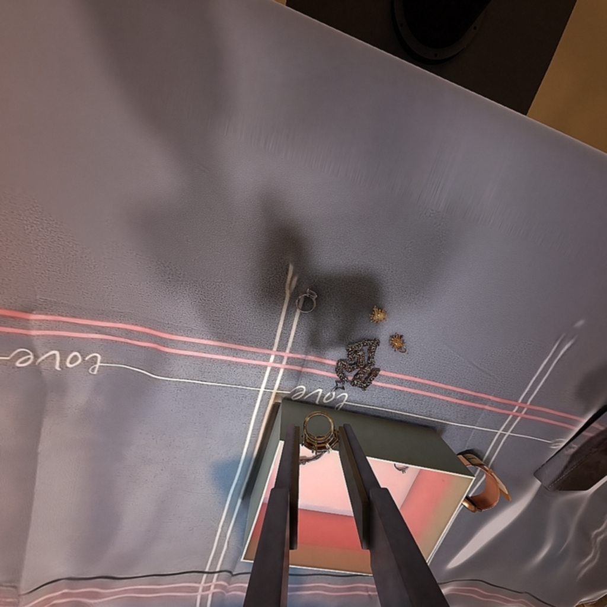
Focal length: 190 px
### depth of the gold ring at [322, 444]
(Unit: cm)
11.7

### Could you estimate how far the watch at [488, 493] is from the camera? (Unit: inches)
9.6

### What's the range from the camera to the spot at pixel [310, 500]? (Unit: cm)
24.4

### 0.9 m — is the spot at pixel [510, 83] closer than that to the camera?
yes

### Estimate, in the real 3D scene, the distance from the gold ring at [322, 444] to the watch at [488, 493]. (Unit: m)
0.304

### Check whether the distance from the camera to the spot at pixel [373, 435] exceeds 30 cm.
no

